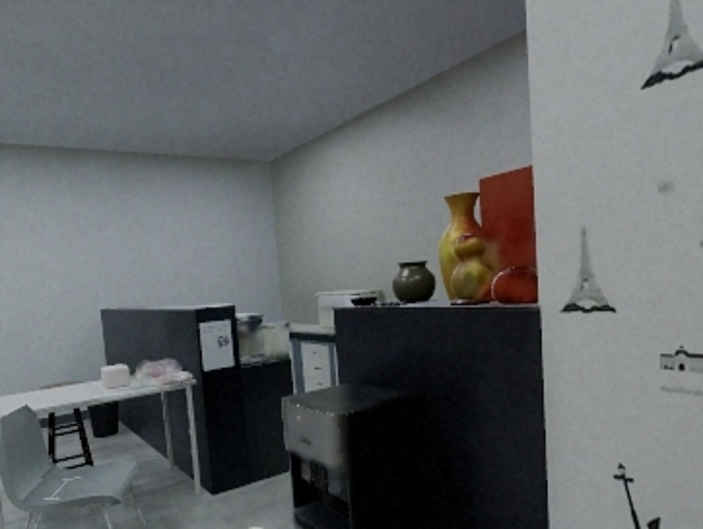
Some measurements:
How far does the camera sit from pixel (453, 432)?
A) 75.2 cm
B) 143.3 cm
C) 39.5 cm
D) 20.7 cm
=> B) 143.3 cm
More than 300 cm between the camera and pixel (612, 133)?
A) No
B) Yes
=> A) No
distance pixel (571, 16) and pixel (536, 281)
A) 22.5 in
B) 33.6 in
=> A) 22.5 in
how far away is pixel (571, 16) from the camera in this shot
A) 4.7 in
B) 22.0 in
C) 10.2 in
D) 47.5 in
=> D) 47.5 in
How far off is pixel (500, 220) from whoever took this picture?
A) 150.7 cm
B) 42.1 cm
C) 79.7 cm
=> A) 150.7 cm
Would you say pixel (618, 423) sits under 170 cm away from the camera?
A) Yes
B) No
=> A) Yes
